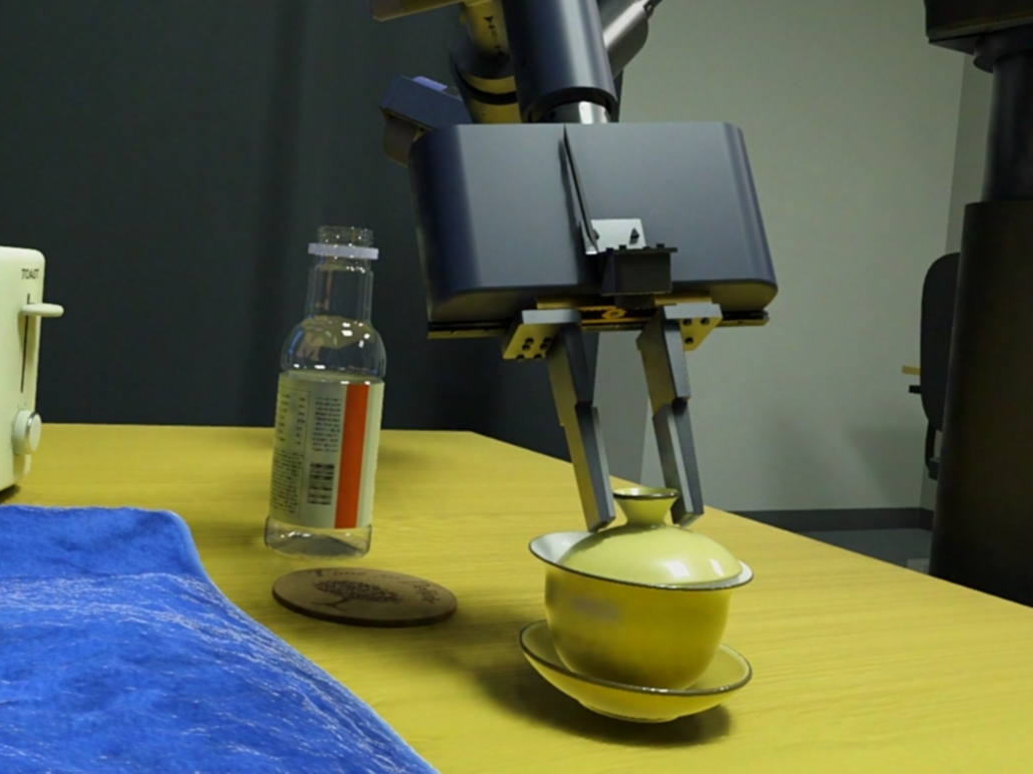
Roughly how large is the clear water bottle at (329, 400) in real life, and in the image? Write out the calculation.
Real size ~ 19.2 cm
Edges: (315, 561), (345, 227)
Size in pixels = sqrt((345 - 315)**2 + (561 - 227)**2) = 335 px
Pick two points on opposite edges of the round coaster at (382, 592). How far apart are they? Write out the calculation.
Real size ~ 9.3 cm
Edges: (272, 589), (457, 606)
Size in pixels = sqrt((457 - 272)**2 + (606 - 589)**2) = 186 px
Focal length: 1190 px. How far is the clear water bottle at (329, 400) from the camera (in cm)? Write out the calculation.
Depth = focal length * real size / size in pixels = 1190 * 19.2 / 335 = 68.2 cm
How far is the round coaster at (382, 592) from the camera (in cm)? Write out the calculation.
Depth = focal length * real size / size in pixels = 1190 * 9.3 / 186 = 59.5 cm
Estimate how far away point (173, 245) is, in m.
1.439
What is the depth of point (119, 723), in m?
0.338
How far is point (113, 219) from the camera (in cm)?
140.4
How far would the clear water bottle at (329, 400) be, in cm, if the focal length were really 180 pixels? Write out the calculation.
Depth = focal length * real size / size in pixels = 180 * 19.2 / 335 = 10.3 cm
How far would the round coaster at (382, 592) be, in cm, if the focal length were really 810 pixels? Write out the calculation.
Depth = focal length * real size / size in pixels = 810 * 9.3 / 186 = 40.5 cm
